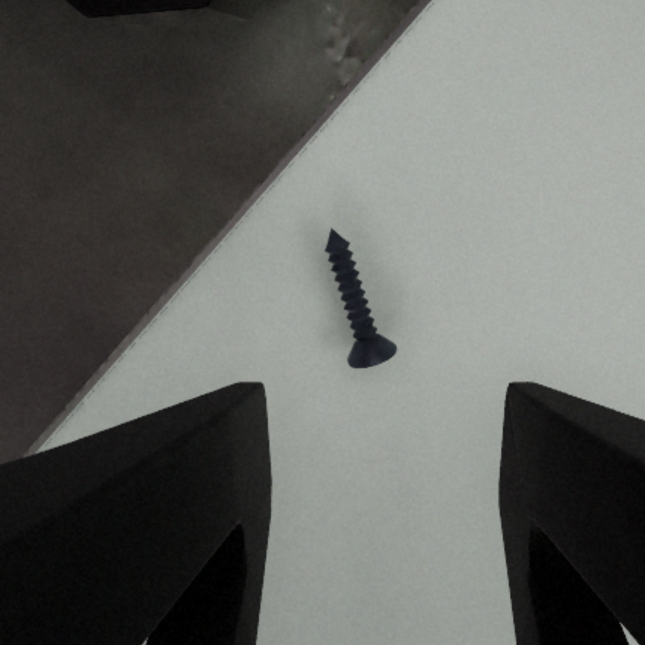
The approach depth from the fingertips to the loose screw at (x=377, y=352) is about 26 millimetres.
